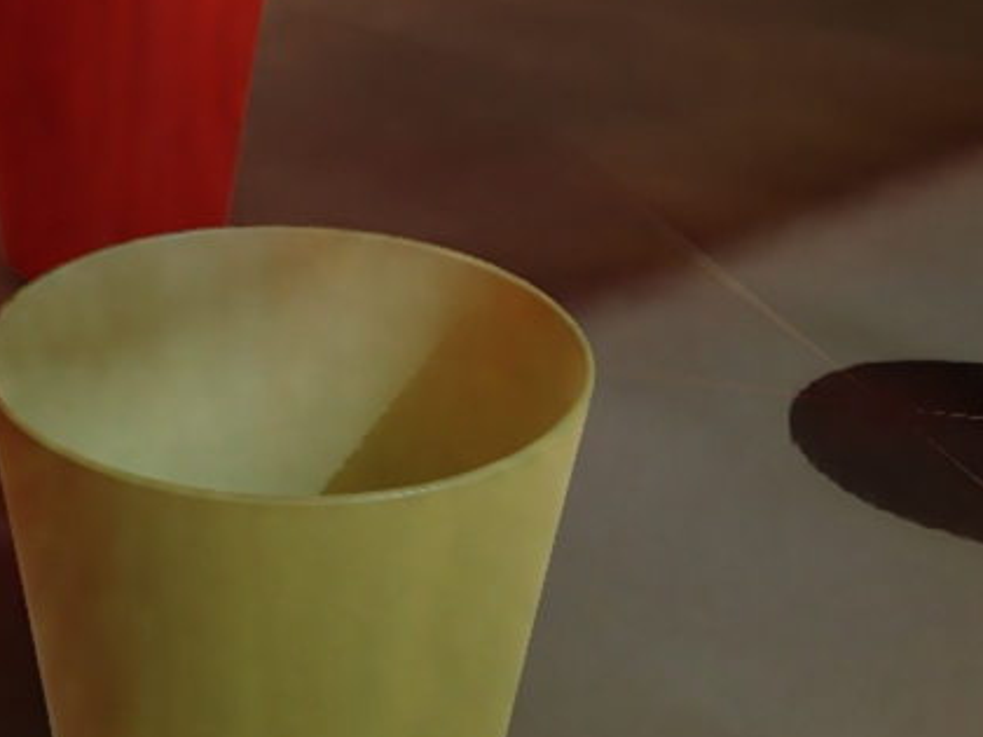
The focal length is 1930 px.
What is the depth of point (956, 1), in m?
0.678
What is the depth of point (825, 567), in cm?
33.8
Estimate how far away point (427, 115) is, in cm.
56.1
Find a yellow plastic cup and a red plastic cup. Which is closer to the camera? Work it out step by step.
Yellow plastic cup: pixel (207, 410), depth ~ 27.6 cm
Red plastic cup: pixel (129, 22), depth ~ 40.8 cm
Comparison: 27.6 < 40.8
Answer: yellow plastic cup
